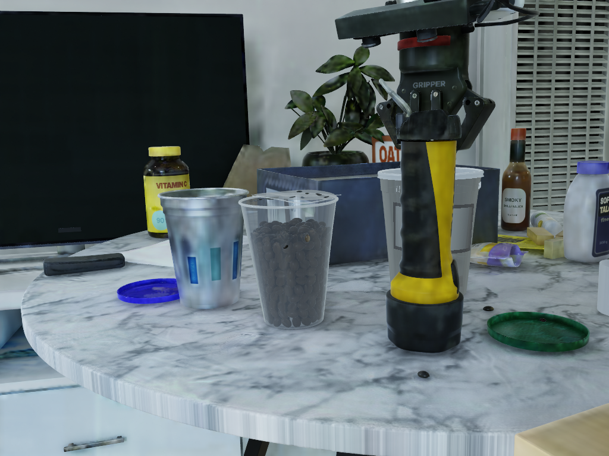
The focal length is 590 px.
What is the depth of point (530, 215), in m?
1.199
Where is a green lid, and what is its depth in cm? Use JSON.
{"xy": [560, 336], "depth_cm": 51.7}
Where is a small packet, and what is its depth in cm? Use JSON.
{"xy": [513, 252], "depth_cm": 78.0}
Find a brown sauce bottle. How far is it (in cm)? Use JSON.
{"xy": [520, 195], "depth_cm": 100.9}
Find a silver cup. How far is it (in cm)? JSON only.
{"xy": [216, 212], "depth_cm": 60.2}
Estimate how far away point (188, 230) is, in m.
0.607
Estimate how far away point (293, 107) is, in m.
1.539
